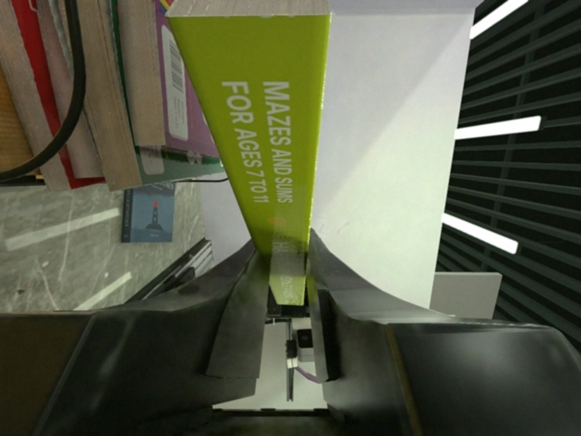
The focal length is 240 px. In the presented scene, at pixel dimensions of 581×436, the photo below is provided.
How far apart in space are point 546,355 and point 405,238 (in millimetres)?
971

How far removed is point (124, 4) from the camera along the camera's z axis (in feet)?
0.431

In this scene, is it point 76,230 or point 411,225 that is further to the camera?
point 411,225

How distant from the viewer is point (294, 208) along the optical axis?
7.1 centimetres

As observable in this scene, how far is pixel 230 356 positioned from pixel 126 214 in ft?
1.585

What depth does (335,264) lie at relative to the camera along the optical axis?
85mm

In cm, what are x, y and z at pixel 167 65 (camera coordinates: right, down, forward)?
(-7.5, -9.2, 14.4)

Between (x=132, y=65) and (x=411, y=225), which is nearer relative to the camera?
(x=132, y=65)

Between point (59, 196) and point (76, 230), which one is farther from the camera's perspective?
point (76, 230)

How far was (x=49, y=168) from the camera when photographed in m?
0.148

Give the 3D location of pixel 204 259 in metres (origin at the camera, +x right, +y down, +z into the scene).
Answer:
(-0.312, 0.150, 0.866)

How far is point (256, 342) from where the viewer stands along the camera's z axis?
9.9cm

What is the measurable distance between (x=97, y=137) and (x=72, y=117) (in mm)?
62

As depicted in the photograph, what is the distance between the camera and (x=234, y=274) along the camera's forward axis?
7.9 centimetres

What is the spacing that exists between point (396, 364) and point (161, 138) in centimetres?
16.1

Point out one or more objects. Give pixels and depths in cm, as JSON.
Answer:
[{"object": "wire mesh shelf", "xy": [13, 144], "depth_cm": 13.6}, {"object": "light green book", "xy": [268, 43], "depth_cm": 3.4}]

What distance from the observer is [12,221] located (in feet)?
0.909

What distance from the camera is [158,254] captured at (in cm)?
56.6
